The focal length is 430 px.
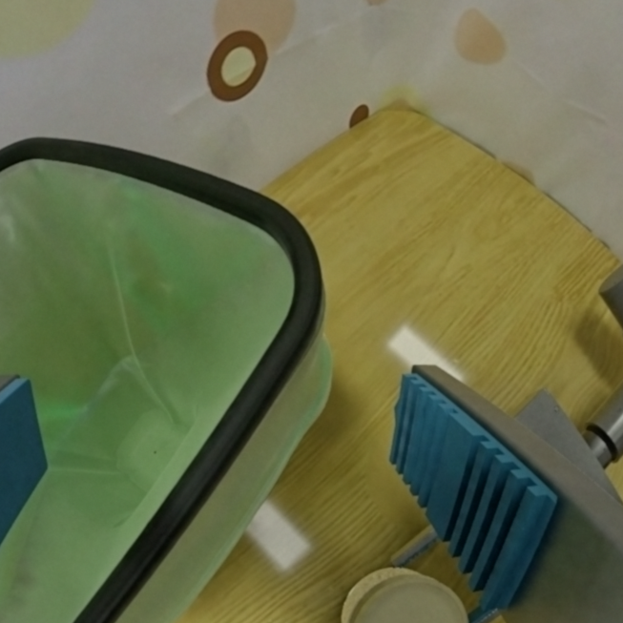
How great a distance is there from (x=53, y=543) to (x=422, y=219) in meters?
0.474

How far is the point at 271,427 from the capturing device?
141mm

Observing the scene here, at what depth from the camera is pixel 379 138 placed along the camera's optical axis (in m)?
0.557

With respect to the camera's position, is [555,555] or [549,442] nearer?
[555,555]

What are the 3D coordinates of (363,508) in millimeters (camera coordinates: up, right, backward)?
(-167, 50, -343)

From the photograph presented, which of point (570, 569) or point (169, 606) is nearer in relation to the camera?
point (570, 569)

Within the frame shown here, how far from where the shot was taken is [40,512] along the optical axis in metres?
0.184

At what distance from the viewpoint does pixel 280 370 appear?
11.8 cm

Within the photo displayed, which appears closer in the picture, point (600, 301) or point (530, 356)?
point (530, 356)

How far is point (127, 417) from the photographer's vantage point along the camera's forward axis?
321 millimetres

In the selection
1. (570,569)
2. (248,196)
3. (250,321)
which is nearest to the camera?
(570,569)

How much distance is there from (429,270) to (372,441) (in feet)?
0.644

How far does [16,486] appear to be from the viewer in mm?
58

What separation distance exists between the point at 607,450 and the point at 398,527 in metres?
0.193

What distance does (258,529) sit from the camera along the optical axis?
33.3cm

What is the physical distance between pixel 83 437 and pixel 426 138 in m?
0.554

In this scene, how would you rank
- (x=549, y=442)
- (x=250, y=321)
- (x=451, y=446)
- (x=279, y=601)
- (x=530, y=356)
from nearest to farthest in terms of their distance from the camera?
(x=451, y=446), (x=250, y=321), (x=549, y=442), (x=279, y=601), (x=530, y=356)

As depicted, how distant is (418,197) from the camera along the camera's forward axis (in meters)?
0.506

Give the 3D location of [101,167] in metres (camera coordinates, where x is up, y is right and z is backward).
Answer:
(0.072, -0.091, -0.175)

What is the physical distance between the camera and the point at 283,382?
0.121m

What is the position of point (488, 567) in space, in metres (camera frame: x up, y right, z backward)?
(-0.034, 0.027, -0.050)

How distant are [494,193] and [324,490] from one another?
1.378 ft

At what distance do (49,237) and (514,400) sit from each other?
0.414 m
